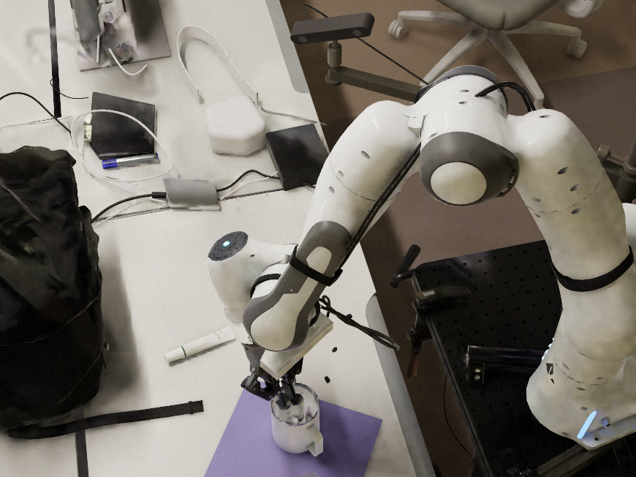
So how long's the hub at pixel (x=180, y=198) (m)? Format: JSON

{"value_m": 0.11}

